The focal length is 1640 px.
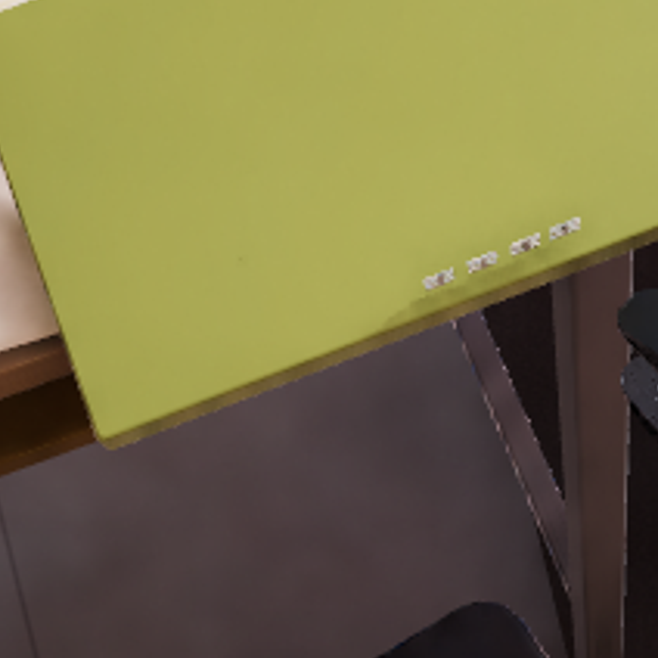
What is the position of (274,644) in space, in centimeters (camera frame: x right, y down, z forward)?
(-3.8, 22.3, 117.1)

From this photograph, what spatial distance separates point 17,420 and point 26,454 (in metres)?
0.013

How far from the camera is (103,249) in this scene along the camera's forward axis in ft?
1.450

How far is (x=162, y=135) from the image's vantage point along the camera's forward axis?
1.475ft

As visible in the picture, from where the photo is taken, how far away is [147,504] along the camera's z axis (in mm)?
1237

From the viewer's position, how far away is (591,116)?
1.429 feet

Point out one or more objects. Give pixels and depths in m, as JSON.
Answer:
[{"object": "green book", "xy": [429, 141], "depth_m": 0.439}]

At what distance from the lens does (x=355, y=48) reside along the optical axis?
0.450 m

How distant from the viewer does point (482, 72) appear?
1.454 ft

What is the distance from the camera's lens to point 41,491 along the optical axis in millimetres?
1255

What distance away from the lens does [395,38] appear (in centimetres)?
44.9

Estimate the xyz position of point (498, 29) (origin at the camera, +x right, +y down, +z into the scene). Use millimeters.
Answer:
(46, -82, 446)

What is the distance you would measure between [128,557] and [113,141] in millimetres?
803
